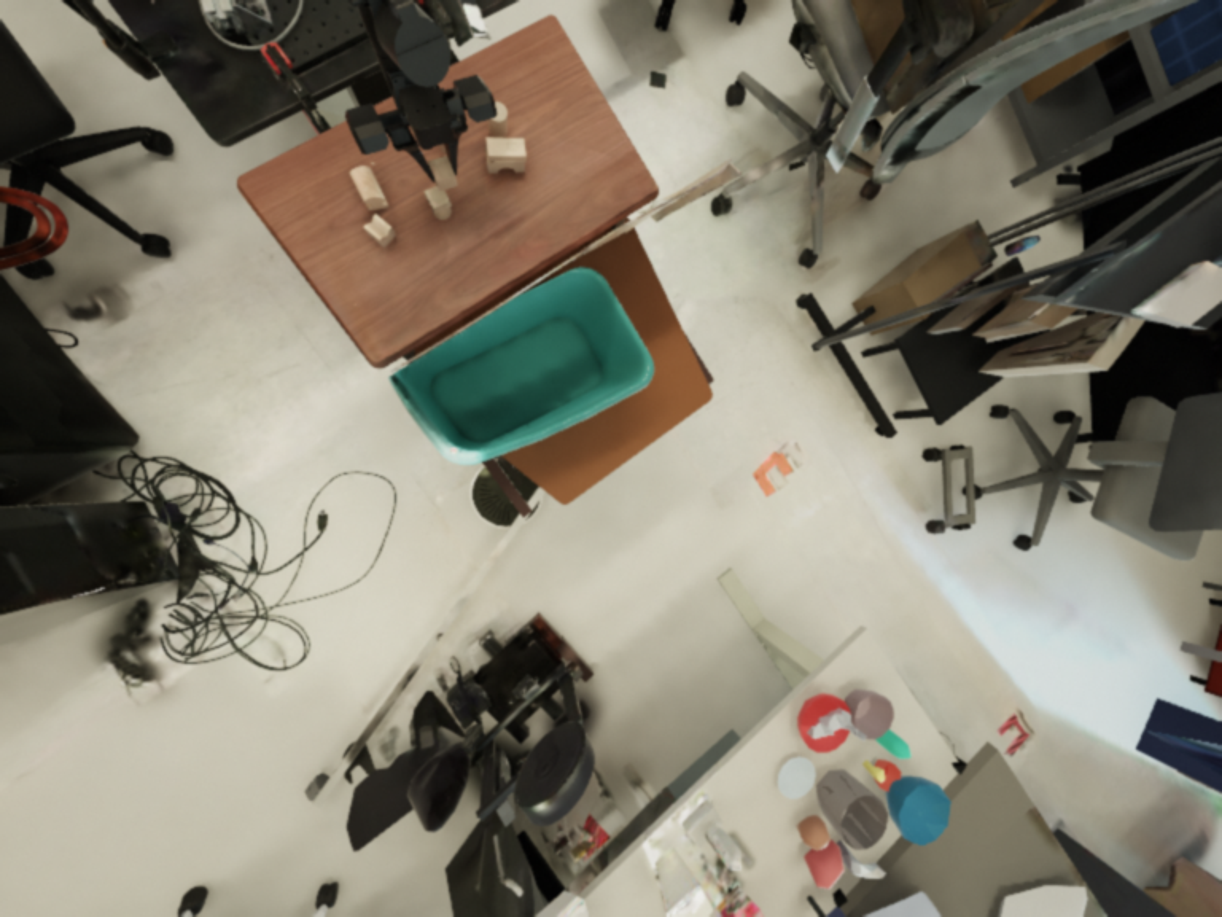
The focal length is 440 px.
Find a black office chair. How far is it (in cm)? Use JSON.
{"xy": [21, 139], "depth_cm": 85.8}
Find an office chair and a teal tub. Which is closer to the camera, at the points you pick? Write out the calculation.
Office chair: at (826, 19), depth ≈ 108.0 cm
Teal tub: at (481, 406), depth ≈ 89.6 cm
Depths: 89.6 < 108.0
Closer: teal tub
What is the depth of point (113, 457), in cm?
121.5
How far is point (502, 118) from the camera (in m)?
0.699
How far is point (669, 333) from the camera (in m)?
0.976
